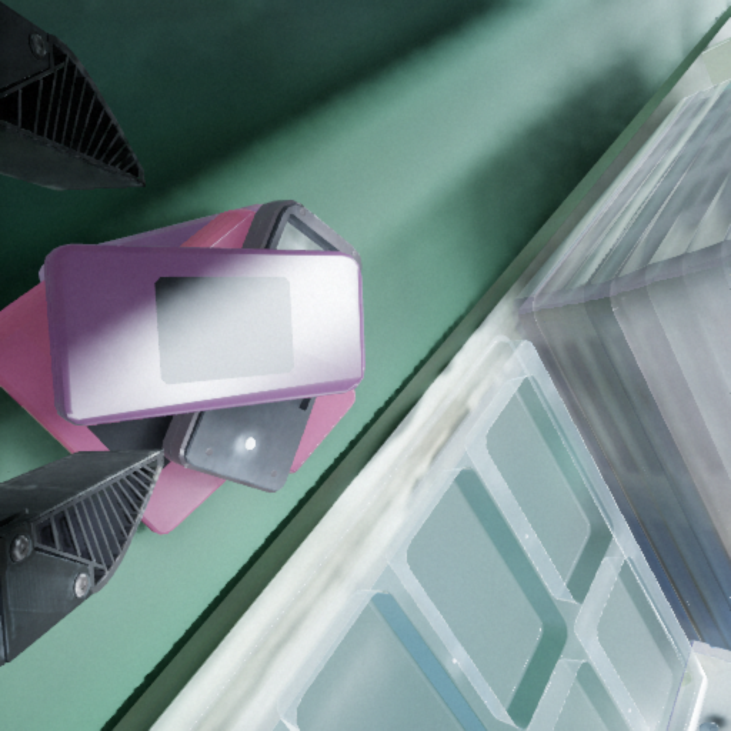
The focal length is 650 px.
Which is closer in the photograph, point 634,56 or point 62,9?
point 62,9

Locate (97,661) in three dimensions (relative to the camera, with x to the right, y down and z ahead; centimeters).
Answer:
(-10.4, 11.5, 25.3)

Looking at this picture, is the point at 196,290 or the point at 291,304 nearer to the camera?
the point at 196,290

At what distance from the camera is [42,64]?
0.134 meters

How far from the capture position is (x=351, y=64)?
397 millimetres

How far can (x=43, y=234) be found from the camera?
0.263 metres

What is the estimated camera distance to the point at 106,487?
0.513 ft

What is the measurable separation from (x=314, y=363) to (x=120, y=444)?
76 mm

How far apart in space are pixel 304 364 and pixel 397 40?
29.3 cm

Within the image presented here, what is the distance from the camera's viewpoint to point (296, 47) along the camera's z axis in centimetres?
36.9

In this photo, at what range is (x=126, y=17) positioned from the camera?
30.1 centimetres

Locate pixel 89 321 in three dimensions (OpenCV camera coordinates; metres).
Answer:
(-0.082, -0.013, 0.192)

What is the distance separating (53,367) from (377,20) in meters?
0.332

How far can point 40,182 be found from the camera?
16.9 centimetres

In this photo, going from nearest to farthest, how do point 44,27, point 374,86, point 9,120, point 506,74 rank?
point 9,120 → point 44,27 → point 374,86 → point 506,74

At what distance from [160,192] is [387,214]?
0.483ft

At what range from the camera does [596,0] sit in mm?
644
